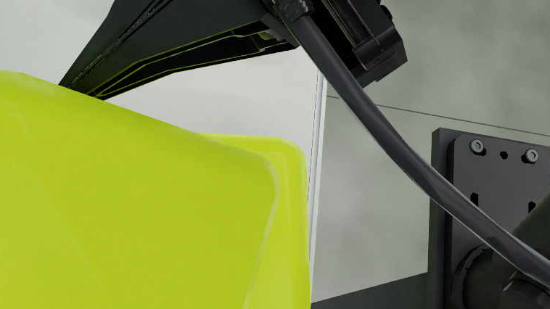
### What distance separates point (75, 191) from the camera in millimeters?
234 millimeters.

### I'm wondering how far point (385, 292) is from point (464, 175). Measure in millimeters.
149 millimeters.

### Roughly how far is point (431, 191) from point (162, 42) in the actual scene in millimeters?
103 millimeters.

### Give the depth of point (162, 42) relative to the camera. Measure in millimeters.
239 millimeters.

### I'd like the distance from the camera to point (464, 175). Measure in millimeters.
488 millimeters.

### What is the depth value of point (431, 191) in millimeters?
174 millimeters.

